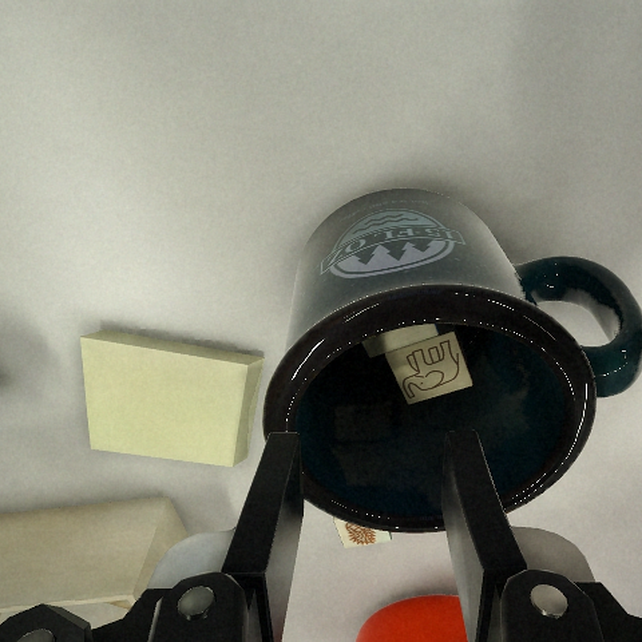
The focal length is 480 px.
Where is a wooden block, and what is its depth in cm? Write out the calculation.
Position in the image: (411, 364)
Opposite edges: (393, 373), (463, 352)
Size in pixels = sqrt((463 - 393)**2 + (373 - 352)**2) = 73 px
Actual size ~ 3.0 cm
Depth = focal length * actual size / size in pixels = 480 * 3.0 / 73 = 19.7 cm
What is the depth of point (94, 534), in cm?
28.2
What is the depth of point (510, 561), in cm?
7.3
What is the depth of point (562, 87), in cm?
18.1
